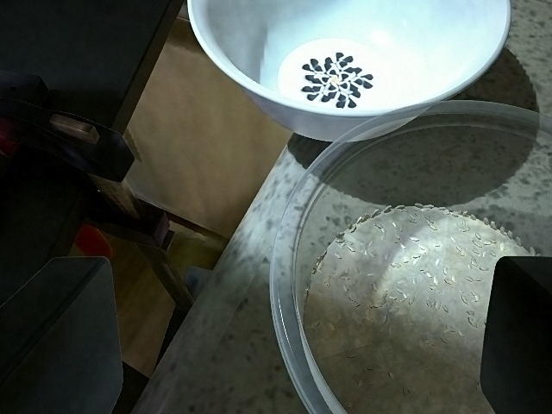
The camera is separated from the white food at [472, 242] by 8.7in.
The distance separating the spot at pixel [109, 326] and the clear round container at [511, 143] is roughly 6.6in.
The depth of the spot at pixel [457, 390] is 7.5in.
Looking through the camera, the clear round container at [511, 143] is about 7.3in away.
Between the spot at pixel [3, 299] and the spot at pixel [109, 326], the object deeper in the scene is the spot at pixel [3, 299].
The image puts the spot at pixel [343, 123] at a depth of 8.2in.
